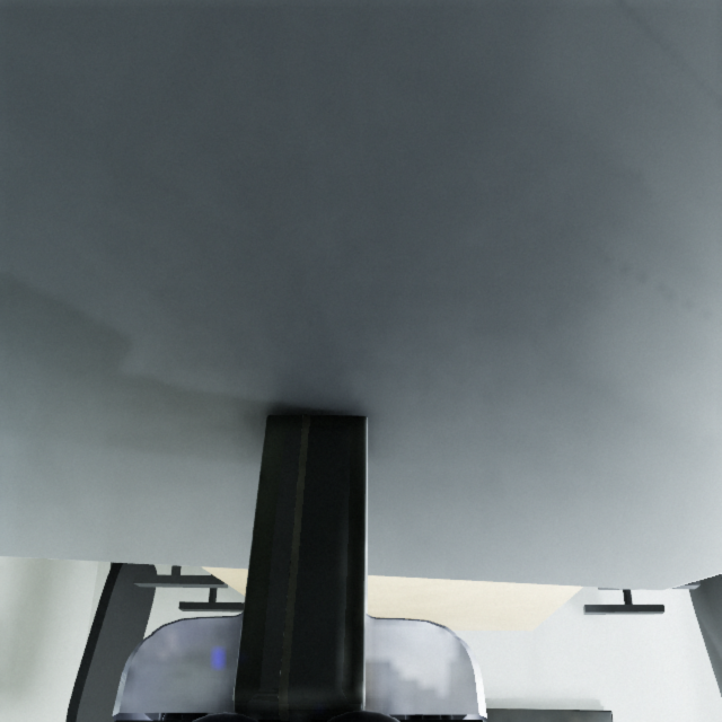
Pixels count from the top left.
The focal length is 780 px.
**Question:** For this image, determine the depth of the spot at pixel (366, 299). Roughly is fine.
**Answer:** ~0.07 meters.

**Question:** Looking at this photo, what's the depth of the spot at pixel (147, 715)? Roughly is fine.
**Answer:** ~0.08 meters.

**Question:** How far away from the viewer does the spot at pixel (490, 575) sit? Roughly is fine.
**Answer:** ~0.20 meters.

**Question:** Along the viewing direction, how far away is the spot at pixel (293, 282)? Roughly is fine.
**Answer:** ~0.07 meters.

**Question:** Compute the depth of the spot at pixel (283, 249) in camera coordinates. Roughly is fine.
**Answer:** ~0.06 meters.

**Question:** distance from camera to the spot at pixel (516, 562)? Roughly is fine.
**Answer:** ~0.18 meters.

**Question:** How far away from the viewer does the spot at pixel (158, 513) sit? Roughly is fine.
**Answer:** ~0.15 meters.

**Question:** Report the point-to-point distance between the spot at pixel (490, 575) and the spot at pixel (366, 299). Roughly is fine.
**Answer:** ~0.15 meters.

